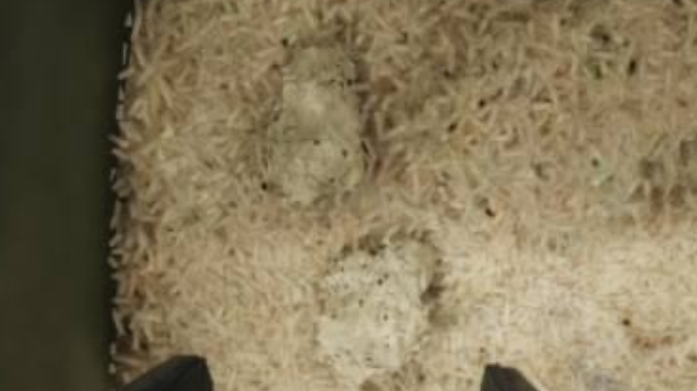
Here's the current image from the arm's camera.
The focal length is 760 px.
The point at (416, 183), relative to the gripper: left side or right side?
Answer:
Pretty sure it's right.
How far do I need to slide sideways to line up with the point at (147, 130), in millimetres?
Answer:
It comes to 59 millimetres to the left.
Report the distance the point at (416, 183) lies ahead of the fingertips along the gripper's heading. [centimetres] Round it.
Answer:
7 centimetres more.
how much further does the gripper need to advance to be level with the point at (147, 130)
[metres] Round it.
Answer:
About 0.08 metres, forward only.
